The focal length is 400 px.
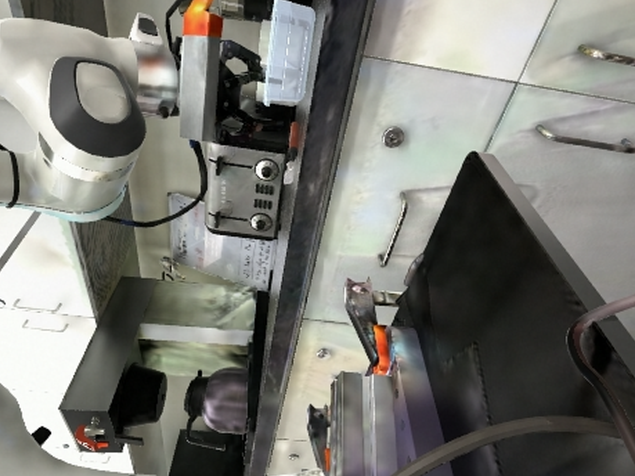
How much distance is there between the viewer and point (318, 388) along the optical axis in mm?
763

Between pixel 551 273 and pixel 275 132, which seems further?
pixel 275 132

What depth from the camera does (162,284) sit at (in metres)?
1.215

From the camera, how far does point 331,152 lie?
0.455 m

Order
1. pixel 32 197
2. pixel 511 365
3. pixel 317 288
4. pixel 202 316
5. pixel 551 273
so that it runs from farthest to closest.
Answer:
pixel 202 316
pixel 317 288
pixel 32 197
pixel 511 365
pixel 551 273

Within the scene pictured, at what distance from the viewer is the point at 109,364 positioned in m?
0.983

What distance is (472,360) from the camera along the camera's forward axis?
0.256 meters

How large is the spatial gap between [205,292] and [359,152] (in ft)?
2.907

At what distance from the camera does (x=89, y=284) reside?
0.988 metres

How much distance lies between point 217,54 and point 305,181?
0.173m

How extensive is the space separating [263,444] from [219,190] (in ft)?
1.871

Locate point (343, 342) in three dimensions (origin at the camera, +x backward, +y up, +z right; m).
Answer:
(-0.679, -0.177, 0.044)

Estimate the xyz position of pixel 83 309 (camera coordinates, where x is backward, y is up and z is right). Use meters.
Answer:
(-1.023, -0.184, -0.605)

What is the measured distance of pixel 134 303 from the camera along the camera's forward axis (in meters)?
1.138

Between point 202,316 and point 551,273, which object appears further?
point 202,316

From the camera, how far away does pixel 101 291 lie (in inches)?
42.14

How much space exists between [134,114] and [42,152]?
0.103 meters
